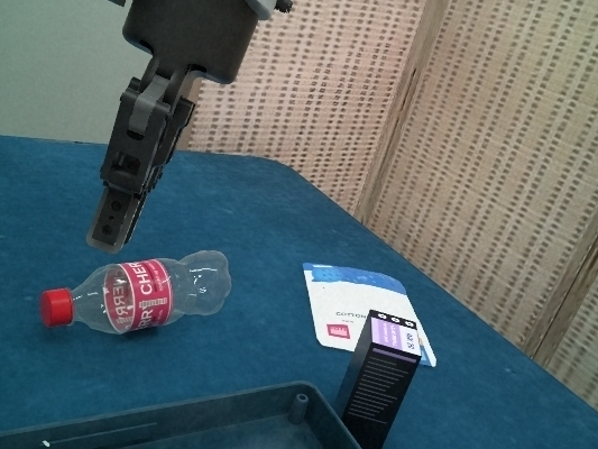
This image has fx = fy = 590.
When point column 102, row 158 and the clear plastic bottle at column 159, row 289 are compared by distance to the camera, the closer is the clear plastic bottle at column 159, row 289.
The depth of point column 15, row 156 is 78.3 centimetres.
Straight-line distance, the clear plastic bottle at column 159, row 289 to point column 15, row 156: 40.8 centimetres.
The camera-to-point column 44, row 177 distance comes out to 75.0 centimetres.
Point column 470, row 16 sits 101.7 centimetres from the camera.
